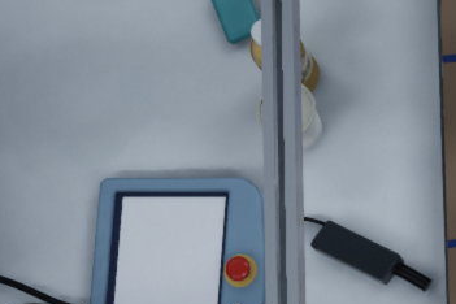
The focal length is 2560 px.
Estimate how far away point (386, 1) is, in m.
3.312
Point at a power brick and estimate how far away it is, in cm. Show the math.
Pixel: (372, 264)
Opposite edges: (318, 233), (428, 287)
Apparent size = sqrt((428 - 318)^2 + (287 - 233)^2) = 123 px
Actual size ≈ 15.6 cm
Depth = focal length * actual size / apparent size = 2560 * 15.6 / 123 = 324.7 cm
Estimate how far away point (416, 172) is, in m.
3.252
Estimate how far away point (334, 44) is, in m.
3.315
